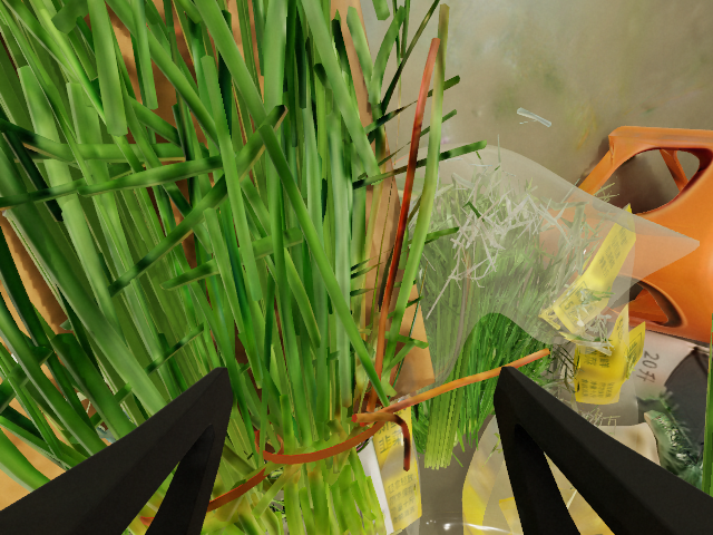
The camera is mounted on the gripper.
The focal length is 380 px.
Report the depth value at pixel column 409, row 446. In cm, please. About 25.2 cm.
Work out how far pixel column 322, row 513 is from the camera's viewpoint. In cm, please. About 23.6 cm.
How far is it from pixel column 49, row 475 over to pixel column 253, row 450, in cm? About 10.7 cm.
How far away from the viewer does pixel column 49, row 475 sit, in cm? About 20.8 cm.
